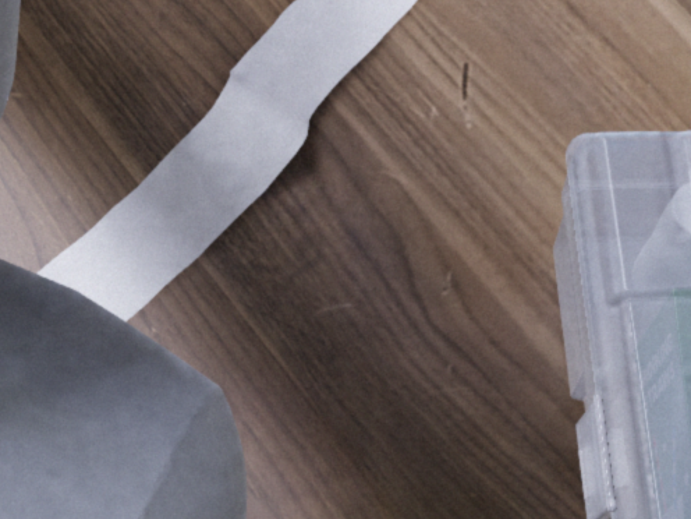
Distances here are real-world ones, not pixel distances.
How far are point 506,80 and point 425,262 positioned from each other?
0.114 meters

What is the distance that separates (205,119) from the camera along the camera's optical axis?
2.951 feet

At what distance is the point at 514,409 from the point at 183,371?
1.404 ft

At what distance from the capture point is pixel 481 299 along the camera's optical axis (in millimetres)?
881

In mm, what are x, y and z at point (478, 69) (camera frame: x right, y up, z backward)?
(69, 98, -935)

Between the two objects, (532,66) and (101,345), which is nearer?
(101,345)

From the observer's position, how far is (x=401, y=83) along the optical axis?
0.927 metres

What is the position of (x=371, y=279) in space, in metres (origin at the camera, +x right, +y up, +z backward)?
(0.013, -0.010, -0.880)

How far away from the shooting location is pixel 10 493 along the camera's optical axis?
0.411 m

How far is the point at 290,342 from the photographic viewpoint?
86.3 cm

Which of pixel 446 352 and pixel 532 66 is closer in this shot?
pixel 446 352

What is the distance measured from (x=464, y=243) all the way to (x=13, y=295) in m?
0.473

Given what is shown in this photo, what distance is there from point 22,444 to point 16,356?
2.2cm

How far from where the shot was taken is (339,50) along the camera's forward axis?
928mm

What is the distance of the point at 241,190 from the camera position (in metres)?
0.891

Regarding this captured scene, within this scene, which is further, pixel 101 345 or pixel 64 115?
pixel 64 115

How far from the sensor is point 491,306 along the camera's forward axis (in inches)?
34.65

